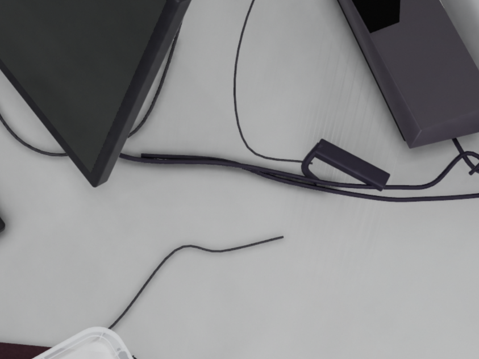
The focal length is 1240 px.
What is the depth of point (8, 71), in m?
1.43
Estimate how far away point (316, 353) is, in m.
1.42
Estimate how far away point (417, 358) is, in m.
1.44
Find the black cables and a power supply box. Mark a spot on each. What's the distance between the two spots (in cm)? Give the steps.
Black cables: pixel (216, 162), depth ≈ 147.6 cm
Power supply box: pixel (436, 97), depth ≈ 150.3 cm
Difference in the image plane ≈ 27.8 cm
Depth difference = 150.3 − 147.6 = 2.7 cm
Straight-line distance = √(difference in the image plane² + depth difference²) = √(27.8² + 2.7²) = 27.9 cm
